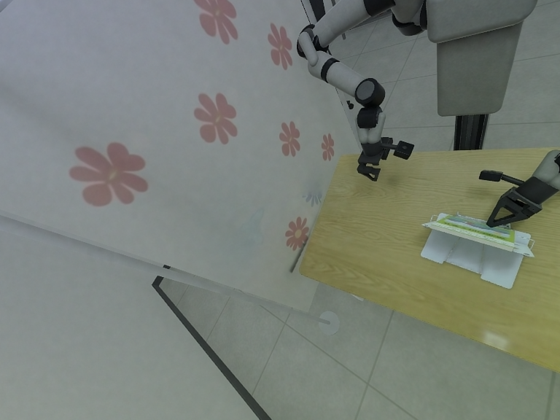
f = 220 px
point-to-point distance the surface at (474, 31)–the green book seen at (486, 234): 19.3 inches.
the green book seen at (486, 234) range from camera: 20.9 inches.
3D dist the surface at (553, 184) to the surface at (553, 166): 1.6 inches.
